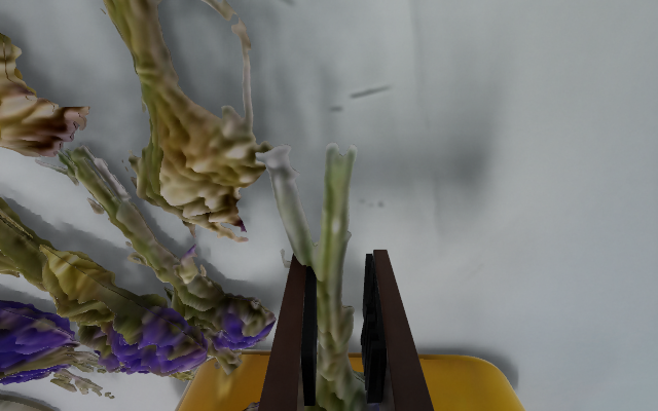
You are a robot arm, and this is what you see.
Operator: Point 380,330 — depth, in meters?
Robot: 0.098
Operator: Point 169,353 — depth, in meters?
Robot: 0.190
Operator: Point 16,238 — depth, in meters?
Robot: 0.181
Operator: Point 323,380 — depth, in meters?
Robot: 0.145
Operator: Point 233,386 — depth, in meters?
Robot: 0.231
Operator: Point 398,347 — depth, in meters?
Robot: 0.094
